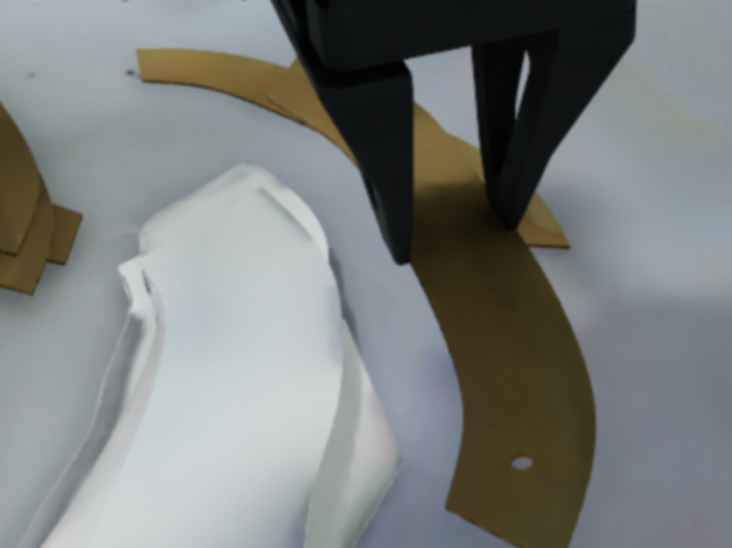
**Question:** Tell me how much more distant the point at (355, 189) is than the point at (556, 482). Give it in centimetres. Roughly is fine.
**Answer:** 19

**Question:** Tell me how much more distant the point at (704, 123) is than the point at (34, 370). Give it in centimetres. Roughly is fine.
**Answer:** 9

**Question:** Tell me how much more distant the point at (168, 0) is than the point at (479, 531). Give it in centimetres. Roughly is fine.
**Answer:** 26

